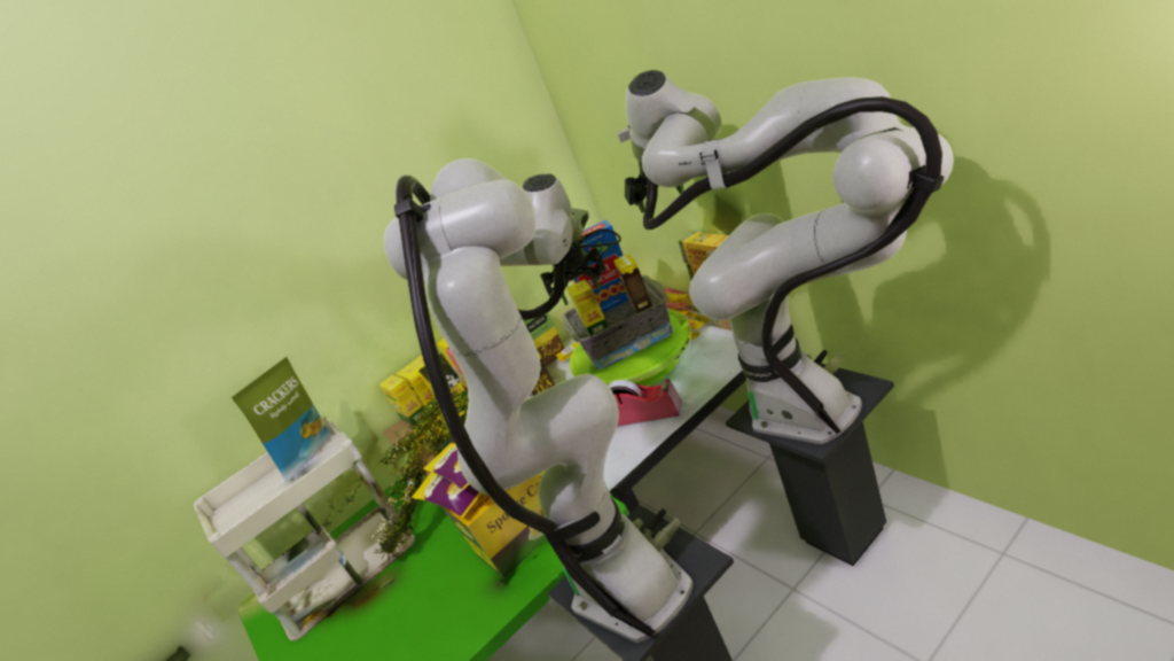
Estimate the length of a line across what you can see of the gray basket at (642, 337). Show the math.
Real size: about 21.5 cm
Edge pixels: (588, 357), (669, 319)
Apparent size = sqrt((669 - 588)^2 + (357 - 319)^2) = 89 px
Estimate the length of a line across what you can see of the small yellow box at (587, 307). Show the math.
Real size: about 12.6 cm
Edge pixels: (576, 282), (598, 331)
Apparent size = sqrt((598 - 576)^2 + (331 - 282)^2) = 54 px
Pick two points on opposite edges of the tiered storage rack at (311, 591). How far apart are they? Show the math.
Real size: about 36.4 cm
Edge pixels: (254, 460), (360, 588)
Apparent size = sqrt((360 - 254)^2 + (588 - 460)^2) = 166 px
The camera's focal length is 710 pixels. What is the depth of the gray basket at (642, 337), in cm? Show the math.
Distance from the camera = focal length * real size / apparent size = 710 * 21.5 / 89 = 171.5 cm
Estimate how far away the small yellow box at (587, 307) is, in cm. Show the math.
Distance from the camera = focal length * real size / apparent size = 710 * 12.6 / 54 = 165.7 cm
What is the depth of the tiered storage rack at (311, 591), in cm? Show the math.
Distance from the camera = focal length * real size / apparent size = 710 * 36.4 / 166 = 155.7 cm
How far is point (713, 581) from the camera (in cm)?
116.2
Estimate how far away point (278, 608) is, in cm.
142.7
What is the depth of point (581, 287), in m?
1.653
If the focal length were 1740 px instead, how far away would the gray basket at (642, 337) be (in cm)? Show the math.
Distance from the camera = focal length * real size / apparent size = 1740 * 21.5 / 89 = 420.3 cm
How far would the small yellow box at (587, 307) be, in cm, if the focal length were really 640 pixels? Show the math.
Distance from the camera = focal length * real size / apparent size = 640 * 12.6 / 54 = 149.3 cm
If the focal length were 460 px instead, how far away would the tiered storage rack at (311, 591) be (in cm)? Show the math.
Distance from the camera = focal length * real size / apparent size = 460 * 36.4 / 166 = 100.9 cm
